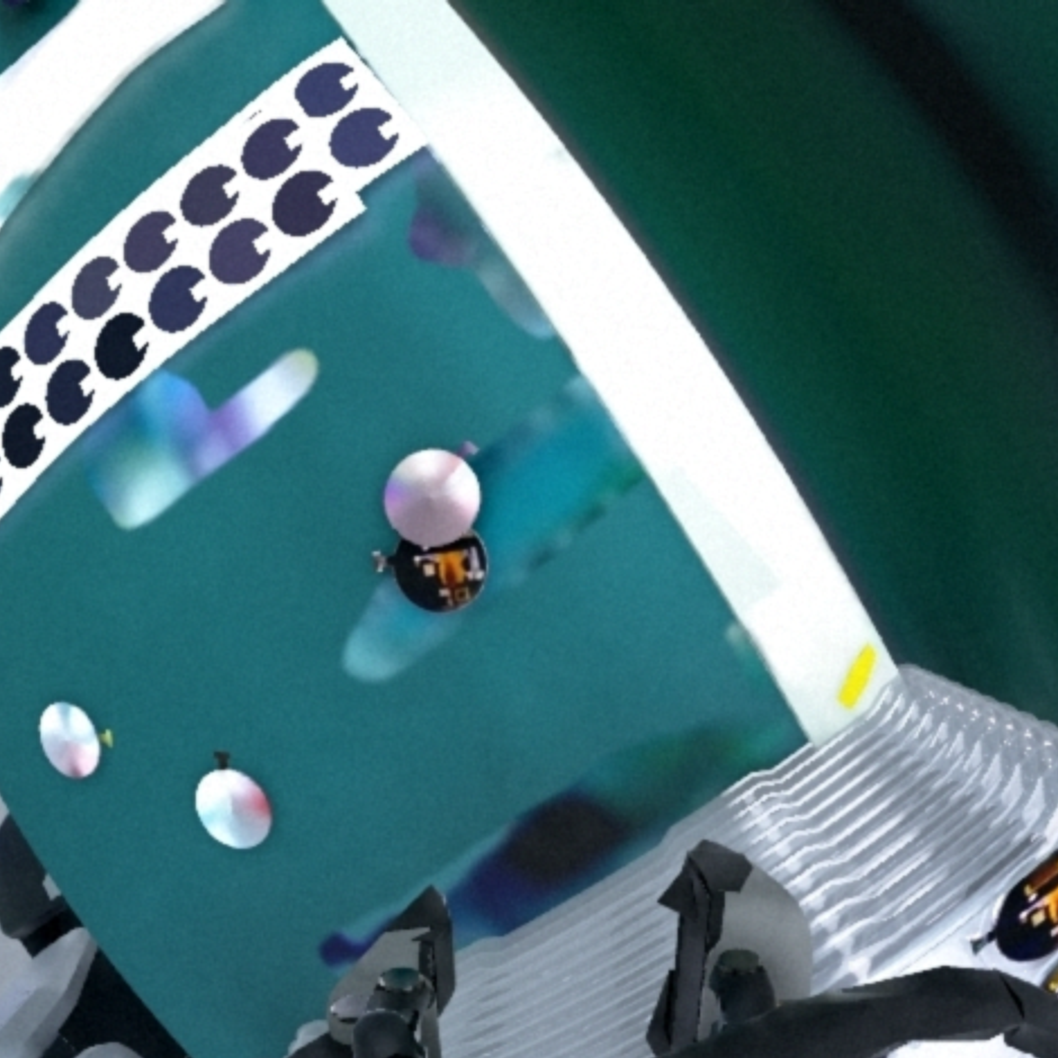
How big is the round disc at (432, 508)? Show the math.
Physical size ≈ 4.5 cm
Endpoints: (432, 450), (432, 547)
Size in pixels = 547 − 450 = 97 px
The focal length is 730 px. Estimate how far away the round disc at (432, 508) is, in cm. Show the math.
Distance = focal length × physical size / size in pixels = 730 × 4.5 / 97 = 33.9 cm
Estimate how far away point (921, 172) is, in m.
0.34
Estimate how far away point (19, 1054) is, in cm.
30.0
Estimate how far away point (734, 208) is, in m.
0.34
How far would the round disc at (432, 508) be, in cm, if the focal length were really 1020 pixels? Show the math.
Distance = focal length × physical size / size in pixels = 1020 × 4.5 / 97 = 47.3 cm
